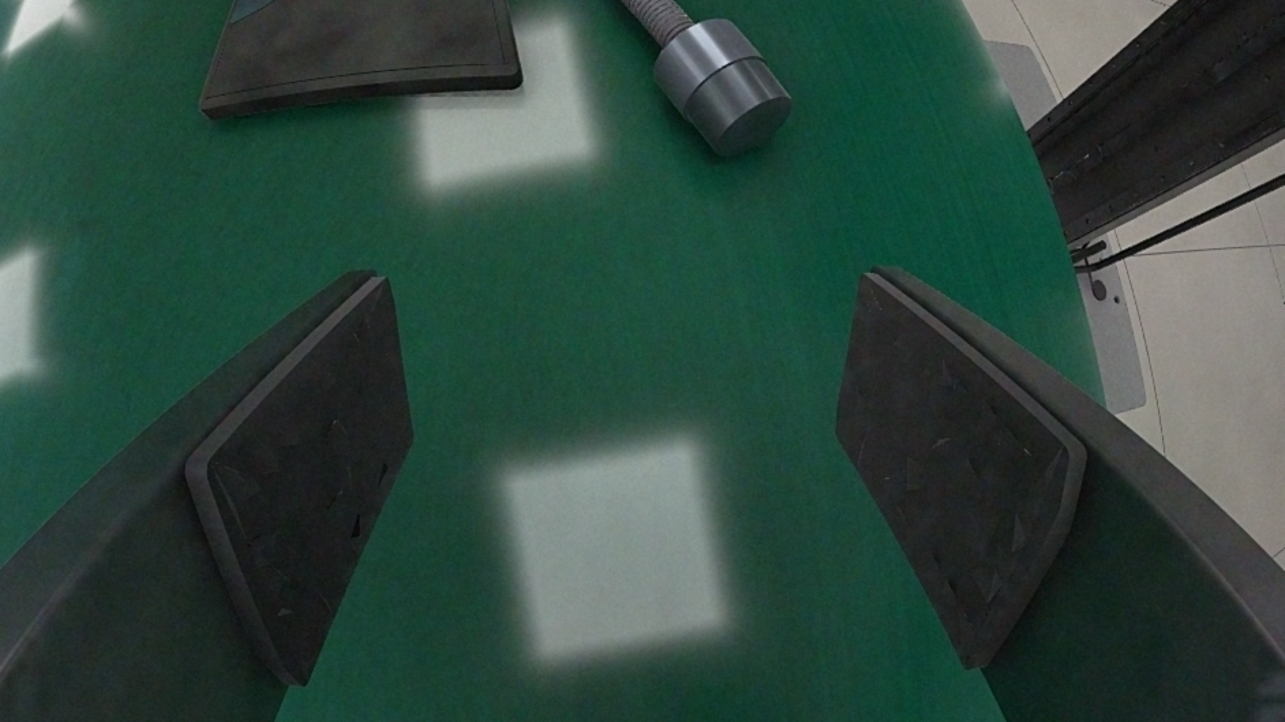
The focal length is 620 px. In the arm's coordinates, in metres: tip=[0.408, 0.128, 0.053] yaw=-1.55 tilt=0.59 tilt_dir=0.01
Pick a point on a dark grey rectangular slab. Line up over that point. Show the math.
Dark grey rectangular slab: pixel (314, 38)
Going straight down, the gripper lands at: (611, 421)
Offset right in the picture ≈ -0.104 m
Offset up in the picture ≈ 0.141 m
Picture right, in the arm's axes = (cos(yaw), sin(yaw)) = (cos(-1.55), sin(-1.55)) = (0.021, -1.000)
Picture up, in the arm's axes = (-sin(yaw), cos(yaw)) = (1.000, 0.021)
Move = offset right × picture right + offset up × picture up = -0.104 × (0.021, -1.000) + 0.141 × (1.000, 0.021) = (0.139, 0.107) m
Goal = tip + move = (0.408, 0.128) + (0.139, 0.107) = (0.547, 0.235) m
Length of the move = √(0.139² + 0.107²) = 0.175 m
Lined up to begin with (within 0.02 m)? 0.175 ≥ 0.02, so no
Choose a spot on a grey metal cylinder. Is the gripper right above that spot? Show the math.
Grey metal cylinder: pixel (730, 93)
Going straight down, the gripper lands at: (611, 421)
Offset right in the picture ≈ 0.036 m
Offset up in the picture ≈ 0.090 m
Picture right, in the arm's axes = (cos(yaw), sin(yaw)) = (cos(-1.55), sin(-1.55)) = (0.021, -1.000)
Picture up, in the arm's axes = (-sin(yaw), cos(yaw)) = (1.000, 0.021)
Move = offset right × picture right + offset up × picture up = 0.036 × (0.021, -1.000) + 0.090 × (1.000, 0.021) = (0.091, -0.034) m
Goal = tip + move = (0.408, 0.128) + (0.091, -0.034) = (0.499, 0.094) m
Length of the move = √(0.091² + (-0.034)²) = 0.097 m
Lined up (within 0.02 m)? 0.097 ≥ 0.02, so no
